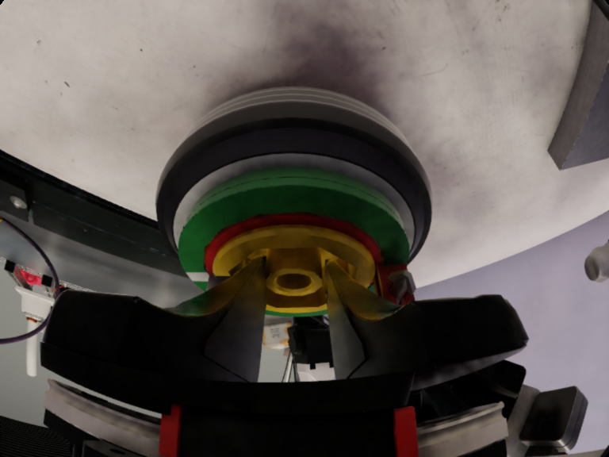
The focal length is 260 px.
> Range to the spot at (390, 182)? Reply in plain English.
From the viewpoint of this photo, the spot at (390, 182) is 4.1 inches away.
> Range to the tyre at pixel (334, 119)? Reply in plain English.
From the viewpoint of this photo, the tyre at pixel (334, 119) is 3.6 inches away.
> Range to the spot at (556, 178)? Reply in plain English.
From the viewpoint of this photo, the spot at (556, 178) is 8.6 inches away.
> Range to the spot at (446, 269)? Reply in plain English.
From the viewpoint of this photo, the spot at (446, 269) is 19.6 inches away.
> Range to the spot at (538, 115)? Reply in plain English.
From the viewpoint of this photo, the spot at (538, 115) is 5.6 inches away.
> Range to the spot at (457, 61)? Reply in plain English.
From the viewpoint of this photo, the spot at (457, 61) is 4.6 inches away.
